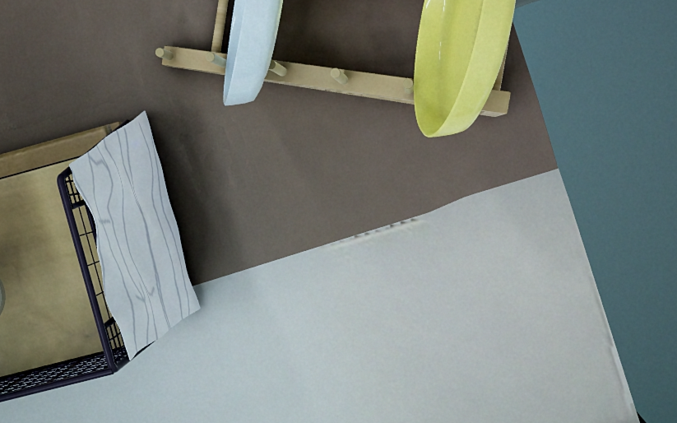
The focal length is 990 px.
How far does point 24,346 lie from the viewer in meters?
0.819

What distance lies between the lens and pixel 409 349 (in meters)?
0.939

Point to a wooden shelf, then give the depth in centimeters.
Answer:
(67, 276), 81.2 centimeters

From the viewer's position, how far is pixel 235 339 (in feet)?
3.116

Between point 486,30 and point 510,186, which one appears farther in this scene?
point 510,186

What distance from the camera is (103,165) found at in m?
0.782

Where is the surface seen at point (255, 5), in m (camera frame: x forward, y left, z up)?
(0.724, 0.061, 0.151)

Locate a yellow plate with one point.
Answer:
(455, 90)

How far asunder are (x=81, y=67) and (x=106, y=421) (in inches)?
13.54

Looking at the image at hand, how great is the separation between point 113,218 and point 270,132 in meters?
0.198

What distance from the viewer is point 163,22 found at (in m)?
0.931

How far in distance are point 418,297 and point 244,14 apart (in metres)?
0.340

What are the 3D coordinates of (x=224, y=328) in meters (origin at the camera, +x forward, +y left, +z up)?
(0.950, 0.110, -0.113)

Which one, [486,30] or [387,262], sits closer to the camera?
[486,30]

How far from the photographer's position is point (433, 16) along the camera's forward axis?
83.7cm

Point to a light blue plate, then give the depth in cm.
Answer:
(262,18), 73.0 cm

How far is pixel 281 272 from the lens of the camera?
3.091 ft

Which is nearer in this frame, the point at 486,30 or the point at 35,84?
the point at 486,30

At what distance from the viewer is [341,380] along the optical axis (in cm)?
94.5

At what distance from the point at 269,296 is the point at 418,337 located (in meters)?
0.146
